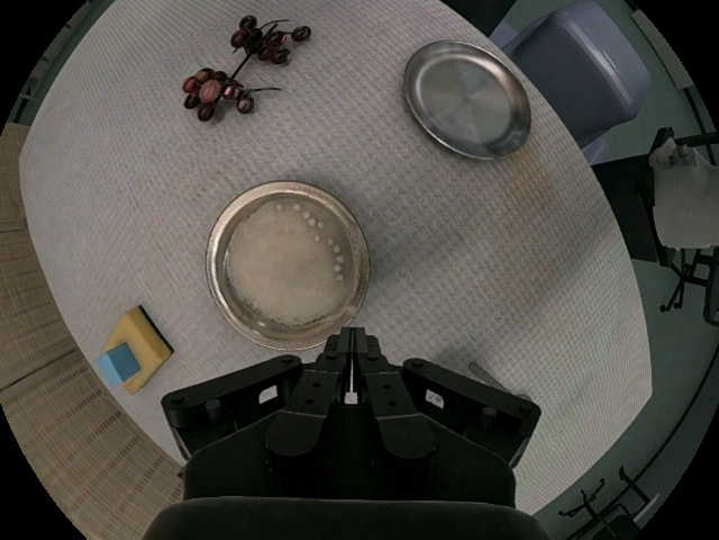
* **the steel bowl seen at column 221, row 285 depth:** 20 cm
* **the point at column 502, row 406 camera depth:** 7 cm
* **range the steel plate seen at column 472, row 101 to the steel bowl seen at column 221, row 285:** 29 cm
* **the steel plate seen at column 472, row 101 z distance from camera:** 21 cm
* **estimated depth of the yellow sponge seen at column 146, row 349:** 21 cm
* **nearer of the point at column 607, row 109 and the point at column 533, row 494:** the point at column 607, row 109
